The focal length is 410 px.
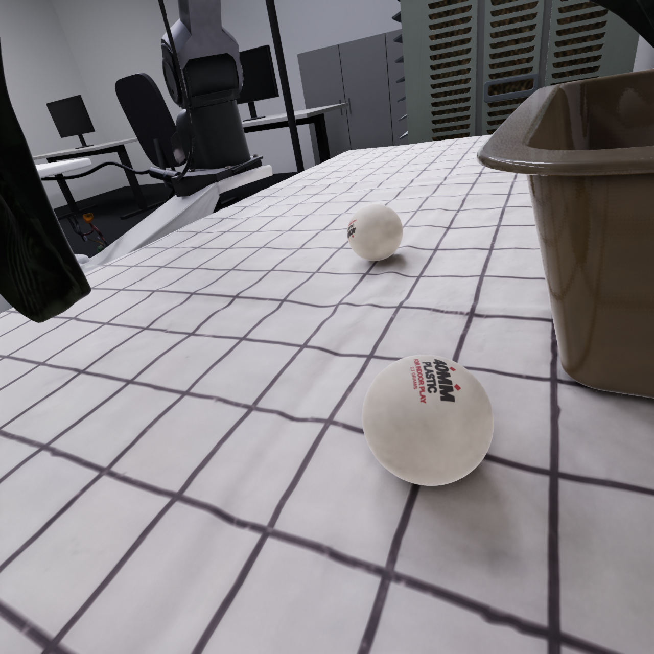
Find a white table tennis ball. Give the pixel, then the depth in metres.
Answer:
(416,436), 0.111 metres

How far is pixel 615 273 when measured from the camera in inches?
4.74

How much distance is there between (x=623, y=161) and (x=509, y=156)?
0.028 m

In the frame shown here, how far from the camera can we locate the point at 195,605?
11.3 cm

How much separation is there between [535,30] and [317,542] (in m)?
0.981

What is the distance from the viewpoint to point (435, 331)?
207 mm

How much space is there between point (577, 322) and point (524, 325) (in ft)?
0.208

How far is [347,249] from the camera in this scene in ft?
1.101

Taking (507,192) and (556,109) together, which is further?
(507,192)

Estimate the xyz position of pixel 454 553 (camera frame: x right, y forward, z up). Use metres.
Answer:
(0.035, 0.111, -0.062)

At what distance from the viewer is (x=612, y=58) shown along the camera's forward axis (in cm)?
75.5

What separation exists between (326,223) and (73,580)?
348mm

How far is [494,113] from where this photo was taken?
0.860m

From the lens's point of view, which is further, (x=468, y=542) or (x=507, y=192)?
(x=507, y=192)

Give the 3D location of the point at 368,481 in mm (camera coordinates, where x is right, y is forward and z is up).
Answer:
(14, 137, -52)

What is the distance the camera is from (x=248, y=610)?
0.357ft

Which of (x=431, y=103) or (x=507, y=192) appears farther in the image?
(x=431, y=103)

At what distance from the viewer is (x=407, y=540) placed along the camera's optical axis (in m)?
0.116
